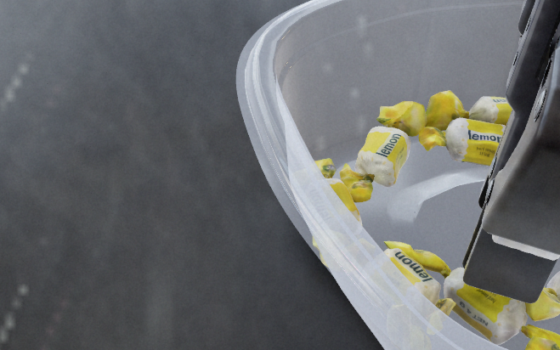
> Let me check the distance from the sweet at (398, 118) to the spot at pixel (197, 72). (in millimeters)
85
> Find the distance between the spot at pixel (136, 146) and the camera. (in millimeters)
315
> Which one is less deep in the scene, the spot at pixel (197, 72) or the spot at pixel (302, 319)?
spot at pixel (302, 319)
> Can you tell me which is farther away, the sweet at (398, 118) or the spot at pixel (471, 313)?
sweet at (398, 118)
